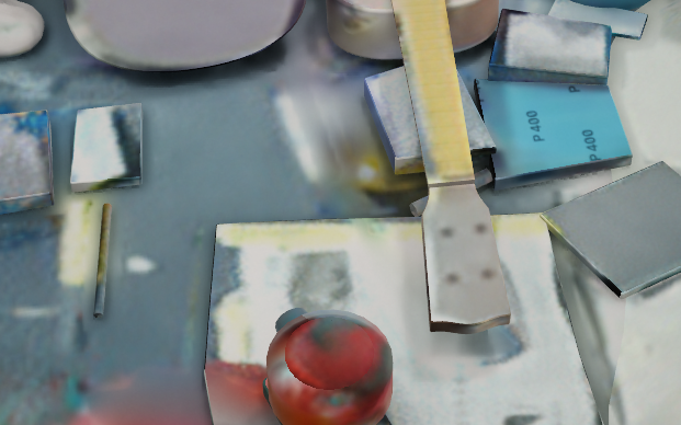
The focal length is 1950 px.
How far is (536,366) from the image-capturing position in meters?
1.575

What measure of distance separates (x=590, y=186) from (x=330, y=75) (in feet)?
0.868

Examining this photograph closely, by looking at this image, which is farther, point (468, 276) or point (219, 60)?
point (219, 60)

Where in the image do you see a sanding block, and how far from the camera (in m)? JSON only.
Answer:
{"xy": [580, 44], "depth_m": 1.779}

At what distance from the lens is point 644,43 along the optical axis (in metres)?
1.811

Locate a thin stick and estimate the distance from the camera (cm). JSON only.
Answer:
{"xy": [102, 248], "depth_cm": 165.4}

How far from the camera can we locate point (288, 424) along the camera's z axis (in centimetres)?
148.0

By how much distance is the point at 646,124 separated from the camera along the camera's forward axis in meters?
1.747

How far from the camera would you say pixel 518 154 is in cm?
170.5

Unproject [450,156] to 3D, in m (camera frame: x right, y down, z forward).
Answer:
(0.090, -0.046, 1.599)

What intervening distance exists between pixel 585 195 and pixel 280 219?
26.4 cm

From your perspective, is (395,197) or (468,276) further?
(395,197)

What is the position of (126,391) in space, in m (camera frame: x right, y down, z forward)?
(-0.172, 0.144, 1.571)

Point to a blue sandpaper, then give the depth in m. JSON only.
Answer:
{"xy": [545, 135], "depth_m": 1.721}

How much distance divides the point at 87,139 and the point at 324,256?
0.804 ft

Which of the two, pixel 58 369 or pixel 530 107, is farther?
pixel 530 107

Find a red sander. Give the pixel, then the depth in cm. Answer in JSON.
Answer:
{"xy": [309, 356], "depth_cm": 146.8}

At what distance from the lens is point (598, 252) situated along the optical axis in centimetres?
164.4

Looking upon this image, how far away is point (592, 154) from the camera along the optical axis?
1.705 metres

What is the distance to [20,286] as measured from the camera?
164.0 cm

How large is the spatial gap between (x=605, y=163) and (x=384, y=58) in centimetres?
22.4
